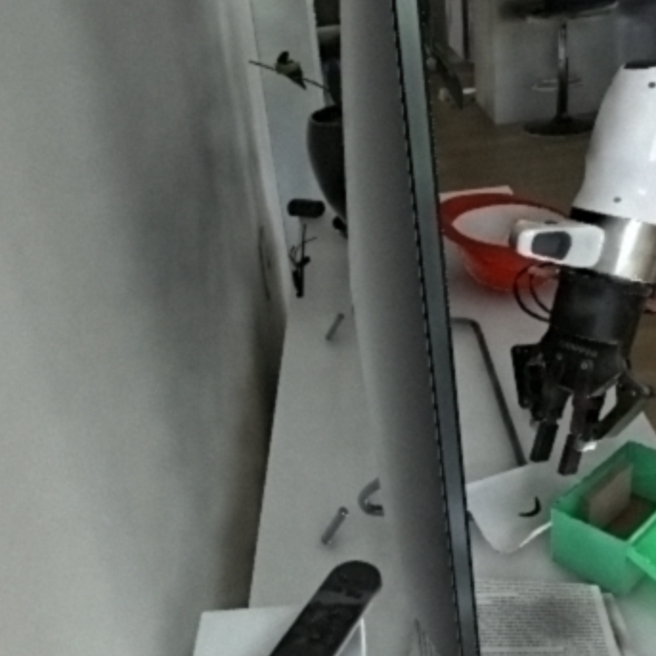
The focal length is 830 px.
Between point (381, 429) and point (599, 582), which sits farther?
point (599, 582)

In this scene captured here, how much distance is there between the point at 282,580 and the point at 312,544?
57mm

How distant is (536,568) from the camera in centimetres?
78.4

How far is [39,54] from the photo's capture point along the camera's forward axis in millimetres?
498

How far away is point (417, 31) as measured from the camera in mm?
402

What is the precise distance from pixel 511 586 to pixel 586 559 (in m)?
0.08

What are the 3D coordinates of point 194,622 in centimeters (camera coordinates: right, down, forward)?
(-11.6, 25.5, 71.0)

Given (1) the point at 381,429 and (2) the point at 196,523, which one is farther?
(2) the point at 196,523

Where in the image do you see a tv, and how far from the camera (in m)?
[383, 173], 0.472 m

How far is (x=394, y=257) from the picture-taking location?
49.2 cm

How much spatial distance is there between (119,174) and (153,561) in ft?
0.96

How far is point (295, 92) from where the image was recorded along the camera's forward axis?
2.14 m

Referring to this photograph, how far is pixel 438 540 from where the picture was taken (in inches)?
22.17

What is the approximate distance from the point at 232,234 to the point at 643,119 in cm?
70.0

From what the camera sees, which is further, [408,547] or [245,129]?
[245,129]

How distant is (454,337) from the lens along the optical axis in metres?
1.22

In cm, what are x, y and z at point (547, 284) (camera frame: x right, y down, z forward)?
(35.3, -6.9, 134.8)

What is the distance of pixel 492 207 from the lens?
56.09 inches
